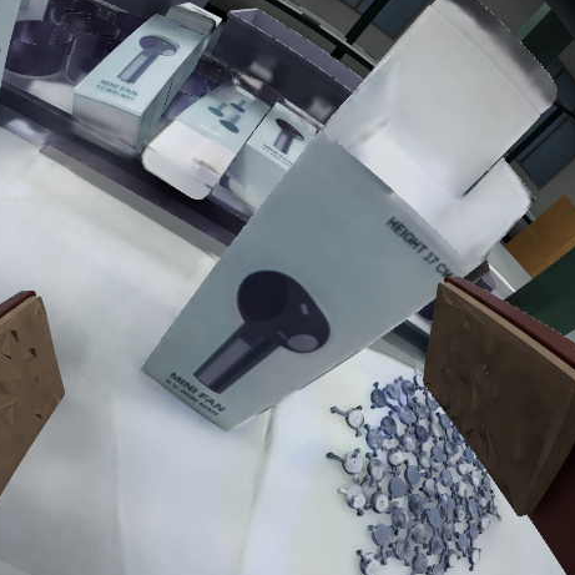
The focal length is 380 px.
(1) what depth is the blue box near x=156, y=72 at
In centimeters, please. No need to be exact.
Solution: 31 centimeters
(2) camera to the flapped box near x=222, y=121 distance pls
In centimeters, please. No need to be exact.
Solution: 37 centimeters
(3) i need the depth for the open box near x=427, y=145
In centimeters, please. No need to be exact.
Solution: 16 centimeters
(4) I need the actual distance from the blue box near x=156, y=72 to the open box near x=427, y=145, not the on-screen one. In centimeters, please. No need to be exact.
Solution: 28 centimeters
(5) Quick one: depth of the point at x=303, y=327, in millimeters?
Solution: 158 millimeters
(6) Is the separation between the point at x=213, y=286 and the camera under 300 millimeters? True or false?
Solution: True
